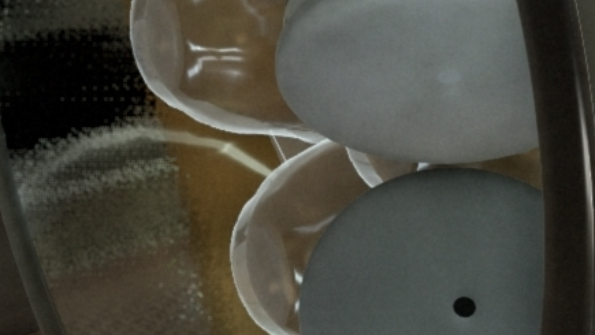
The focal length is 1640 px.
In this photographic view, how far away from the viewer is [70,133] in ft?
1.138

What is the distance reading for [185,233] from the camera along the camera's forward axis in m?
0.347

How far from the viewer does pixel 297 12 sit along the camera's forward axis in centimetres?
20.3

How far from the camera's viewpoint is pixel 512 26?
20.1cm

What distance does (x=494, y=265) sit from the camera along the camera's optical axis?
22.7 cm

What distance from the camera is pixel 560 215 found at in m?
0.190

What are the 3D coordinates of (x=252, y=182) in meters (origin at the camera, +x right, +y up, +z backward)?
(-0.009, -0.003, -0.350)

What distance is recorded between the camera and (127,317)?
0.340 meters

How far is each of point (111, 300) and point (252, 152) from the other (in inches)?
1.69

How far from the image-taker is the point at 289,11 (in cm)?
21.1

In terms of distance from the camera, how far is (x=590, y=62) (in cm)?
20.1

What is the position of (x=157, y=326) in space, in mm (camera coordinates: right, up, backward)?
(-28, -32, -339)

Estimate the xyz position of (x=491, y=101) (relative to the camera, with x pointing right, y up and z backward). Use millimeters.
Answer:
(26, 9, -216)
